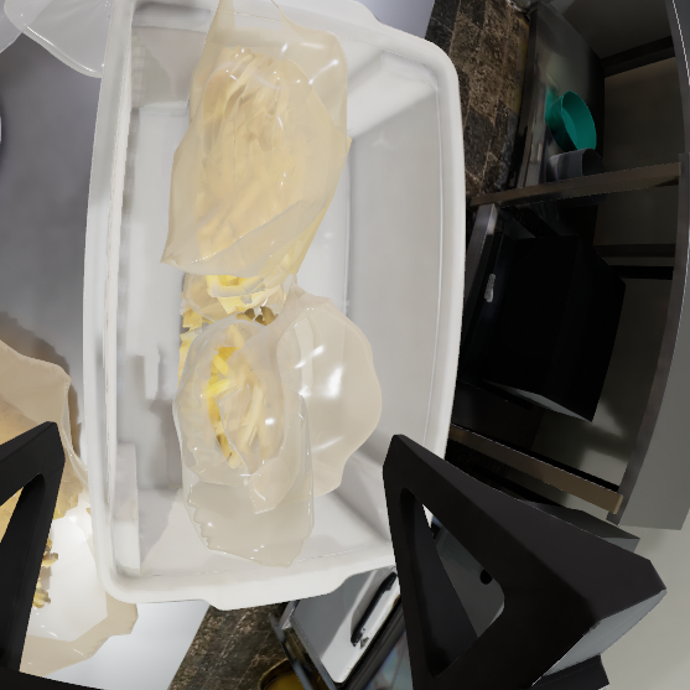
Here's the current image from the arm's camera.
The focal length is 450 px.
Estimate how far from the lens pixel [491, 414] is. Measure in centimeters. Reply in plain English.
The z-distance from the camera to pixel [491, 414] is 160.3 cm.

What's the depth of pixel [581, 336] in this frame (centimeters)? Reply in plain English.
Pixel [581, 336] has a depth from the camera of 130.7 cm.

What's the z-distance of pixel [74, 430] from the camera (centimeters)? Reply in plain English.
Pixel [74, 430] appears at a camera distance of 35.8 cm.

